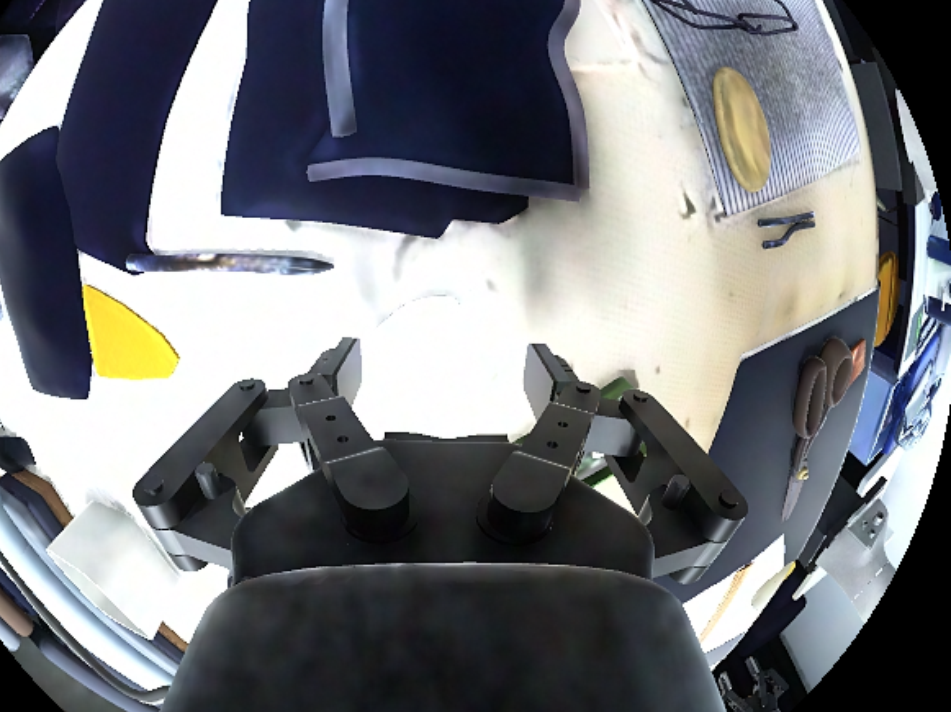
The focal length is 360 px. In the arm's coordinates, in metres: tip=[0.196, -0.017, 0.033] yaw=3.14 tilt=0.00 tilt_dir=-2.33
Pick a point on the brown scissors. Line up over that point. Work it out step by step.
Brown scissors: at (829, 383)
Going straight down, the gripper lands at: (443, 336)
Offset right in the picture ~ 0.327 m
Offset up in the picture ~ -0.028 m
Picture right, in the arm's axes = (cos(yaw), sin(yaw)) = (cos(3.14), sin(3.14)) = (-1.000, 0.002)
Picture up, in the arm's axes = (-sin(yaw), cos(yaw)) = (-0.002, -1.000)
Move = offset right * picture right + offset up * picture up = 0.327 * (-1.000, 0.002) + (-0.028) * (-0.002, -1.000) = (-0.327, 0.029) m
Goal = tip + move = (0.196, -0.017) + (-0.327, 0.029) = (-0.131, 0.012) m
Length of the move = sqrt((-0.327)**2 + 0.029**2) = 0.328 m
Lined up before the move (within 0.02 m)? 0.328 >= 0.02, so no
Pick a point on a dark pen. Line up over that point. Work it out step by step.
Dark pen: at (184, 261)
Going straight down, the gripper lands at: (443, 336)
Offset right in the picture ~ -0.140 m
Offset up in the picture ~ 0.041 m
Picture right, in the arm's axes = (cos(yaw), sin(yaw)) = (cos(3.14), sin(3.14)) = (-1.000, 0.002)
Picture up, in the arm's axes = (-sin(yaw), cos(yaw)) = (-0.002, -1.000)
Move = offset right * picture right + offset up * picture up = -0.140 * (-1.000, 0.002) + 0.041 * (-0.002, -1.000) = (0.140, -0.041) m
Goal = tip + move = (0.196, -0.017) + (0.140, -0.041) = (0.336, -0.058) m
Length of the move = sqrt(0.140**2 + (-0.041)**2) = 0.146 m
Lined up before the move (within 0.02 m)? 0.146 >= 0.02, so no
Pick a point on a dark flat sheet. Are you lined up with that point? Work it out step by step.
Dark flat sheet: at (112, 198)
Going straight down, the gripper lands at: (443, 336)
Offset right in the picture ~ -0.207 m
Offset up in the picture ~ 0.084 m
Picture right, in the arm's axes = (cos(yaw), sin(yaw)) = (cos(3.14), sin(3.14)) = (-1.000, 0.002)
Picture up, in the arm's axes = (-sin(yaw), cos(yaw)) = (-0.002, -1.000)
Move = offset right * picture right + offset up * picture up = -0.207 * (-1.000, 0.002) + 0.084 * (-0.002, -1.000) = (0.207, -0.084) m
Goal = tip + move = (0.196, -0.017) + (0.207, -0.084) = (0.403, -0.101) m
Length of the move = sqrt(0.207**2 + (-0.084)**2) = 0.223 m
Lined up (within 0.02 m)? 0.223 >= 0.02, so no
